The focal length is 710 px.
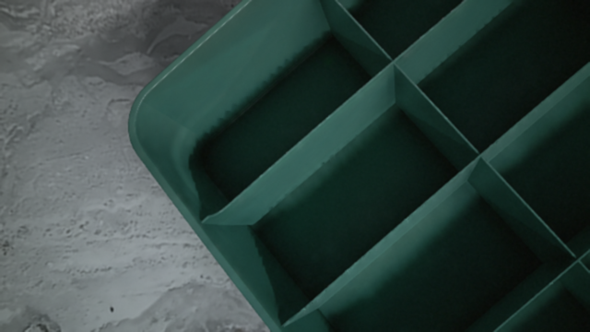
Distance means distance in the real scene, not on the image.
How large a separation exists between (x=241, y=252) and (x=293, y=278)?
0.180ft

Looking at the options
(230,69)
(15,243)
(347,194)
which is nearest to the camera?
(230,69)

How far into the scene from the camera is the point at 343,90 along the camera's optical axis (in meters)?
0.395

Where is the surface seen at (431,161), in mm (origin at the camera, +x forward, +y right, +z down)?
(381, 74, -2)

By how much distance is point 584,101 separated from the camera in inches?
14.76

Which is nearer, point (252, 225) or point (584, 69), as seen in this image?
point (584, 69)

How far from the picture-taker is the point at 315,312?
1.207ft

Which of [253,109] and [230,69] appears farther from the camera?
[253,109]

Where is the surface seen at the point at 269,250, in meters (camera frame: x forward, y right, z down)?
(0.383, -0.014, 0.046)

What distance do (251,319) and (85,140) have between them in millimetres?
142

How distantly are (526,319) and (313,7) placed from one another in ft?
0.632

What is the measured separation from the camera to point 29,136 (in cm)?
41.8

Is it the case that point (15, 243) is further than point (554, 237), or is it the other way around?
point (15, 243)

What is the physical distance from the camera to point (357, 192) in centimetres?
38.5

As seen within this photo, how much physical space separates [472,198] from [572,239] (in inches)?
2.10

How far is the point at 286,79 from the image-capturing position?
1.313 feet

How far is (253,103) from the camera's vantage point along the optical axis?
400mm

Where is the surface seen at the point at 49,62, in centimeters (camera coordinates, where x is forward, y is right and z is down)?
(42.3, -14.6, -6.2)

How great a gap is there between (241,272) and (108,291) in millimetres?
123

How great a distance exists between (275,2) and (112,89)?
130mm

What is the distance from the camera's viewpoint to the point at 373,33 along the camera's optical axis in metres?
0.397

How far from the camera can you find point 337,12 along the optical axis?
34.6cm

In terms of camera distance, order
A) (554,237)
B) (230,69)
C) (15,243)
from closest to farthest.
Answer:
1. (554,237)
2. (230,69)
3. (15,243)
